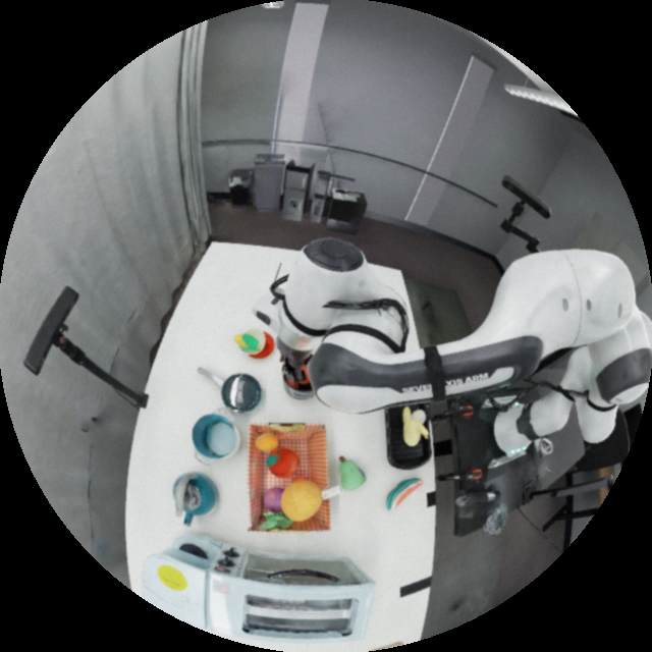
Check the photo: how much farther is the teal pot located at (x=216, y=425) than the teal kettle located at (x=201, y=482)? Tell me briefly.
Around 13.3 centimeters deeper.

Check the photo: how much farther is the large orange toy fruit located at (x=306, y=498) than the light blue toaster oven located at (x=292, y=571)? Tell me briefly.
Around 13.2 centimeters deeper.

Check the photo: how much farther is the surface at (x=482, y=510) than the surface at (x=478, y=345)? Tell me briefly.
Around 25.4 centimeters deeper.

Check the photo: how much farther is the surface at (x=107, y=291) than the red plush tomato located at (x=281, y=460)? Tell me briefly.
Around 29.2 centimeters deeper.

